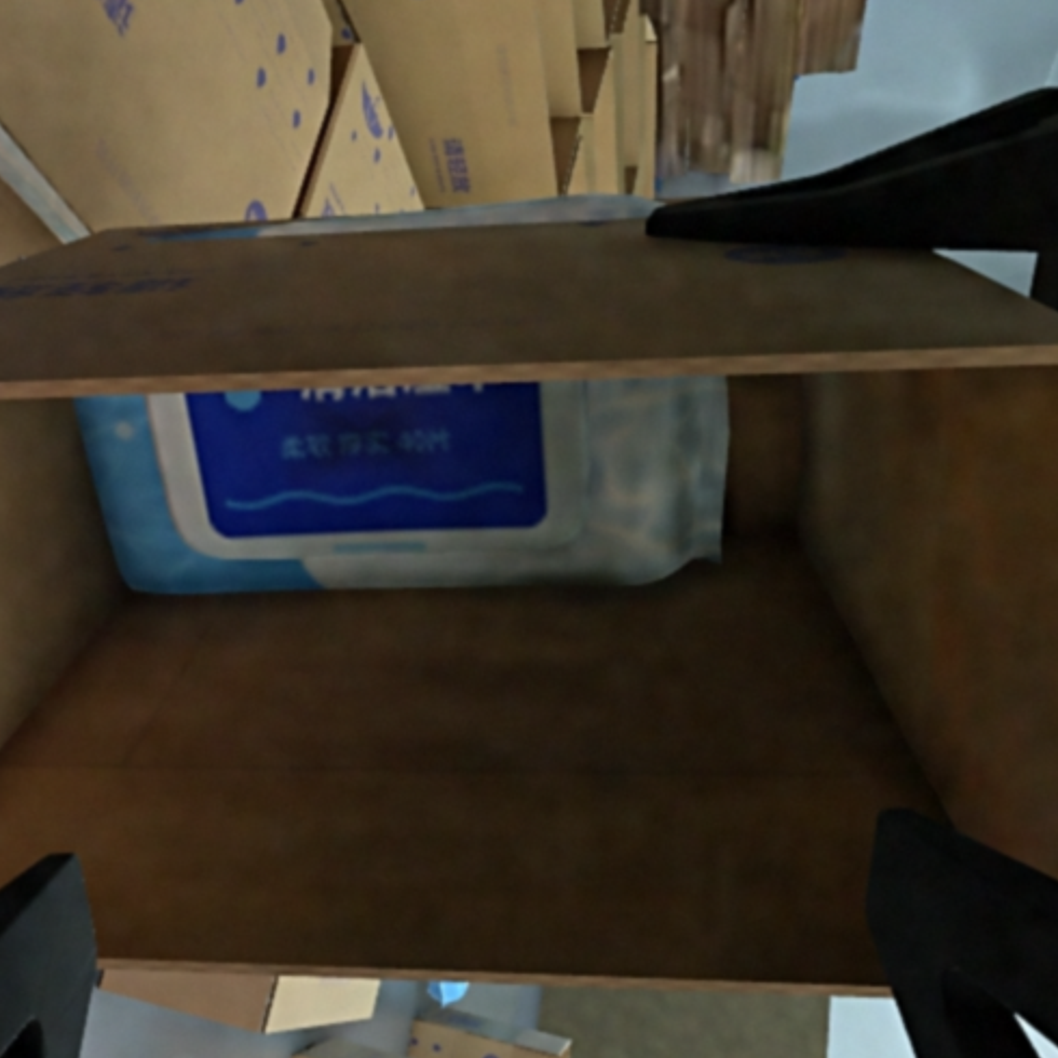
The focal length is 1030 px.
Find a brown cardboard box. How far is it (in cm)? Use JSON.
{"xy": [521, 812], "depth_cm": 17.4}
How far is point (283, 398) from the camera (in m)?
0.230
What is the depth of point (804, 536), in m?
0.260
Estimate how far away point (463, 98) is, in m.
0.595
